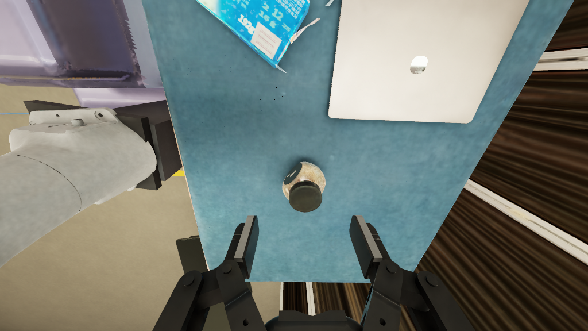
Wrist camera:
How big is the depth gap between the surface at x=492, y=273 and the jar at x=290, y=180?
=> 32.0 centimeters.
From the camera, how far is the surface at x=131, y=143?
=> 33.8 centimeters.
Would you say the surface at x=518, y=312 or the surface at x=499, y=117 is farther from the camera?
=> The surface at x=518, y=312.
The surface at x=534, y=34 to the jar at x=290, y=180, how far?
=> 51.2 centimeters.
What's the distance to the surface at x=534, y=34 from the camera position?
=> 30.9 centimeters.
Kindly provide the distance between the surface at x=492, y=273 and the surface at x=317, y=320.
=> 104.5 centimeters.
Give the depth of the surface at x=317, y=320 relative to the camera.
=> 7.8 centimeters.
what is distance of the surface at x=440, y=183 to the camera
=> 44.7 centimeters.
